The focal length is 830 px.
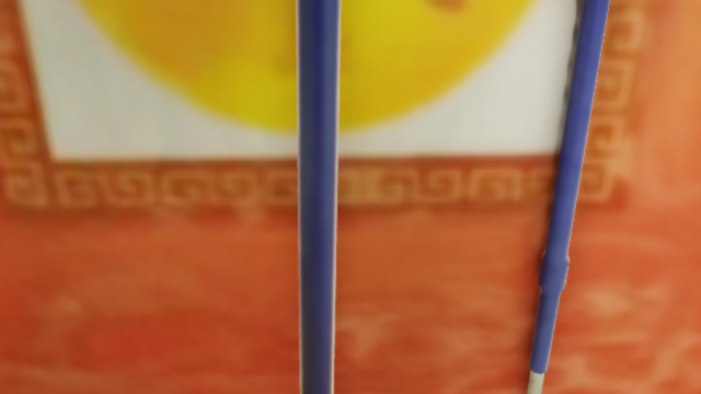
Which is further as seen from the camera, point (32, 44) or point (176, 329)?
point (176, 329)

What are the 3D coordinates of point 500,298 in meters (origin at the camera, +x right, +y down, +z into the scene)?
(0.022, 0.015, 0.121)

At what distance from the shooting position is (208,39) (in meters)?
0.099

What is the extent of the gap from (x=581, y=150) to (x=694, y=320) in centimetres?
3.8

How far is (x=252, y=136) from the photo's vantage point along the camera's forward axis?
0.106 metres

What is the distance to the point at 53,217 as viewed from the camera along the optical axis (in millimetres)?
111

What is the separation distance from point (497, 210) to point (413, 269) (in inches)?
0.58

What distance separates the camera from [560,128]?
107 millimetres

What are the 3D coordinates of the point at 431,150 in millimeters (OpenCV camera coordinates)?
(10, -6, 108)

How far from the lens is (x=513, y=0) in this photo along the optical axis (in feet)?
0.321

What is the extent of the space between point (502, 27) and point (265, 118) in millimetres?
31

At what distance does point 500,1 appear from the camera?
0.321ft

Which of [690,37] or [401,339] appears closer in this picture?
[690,37]

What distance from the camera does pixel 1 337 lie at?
0.121 m

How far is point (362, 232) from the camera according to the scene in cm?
11.4

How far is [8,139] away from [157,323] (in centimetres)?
3.4
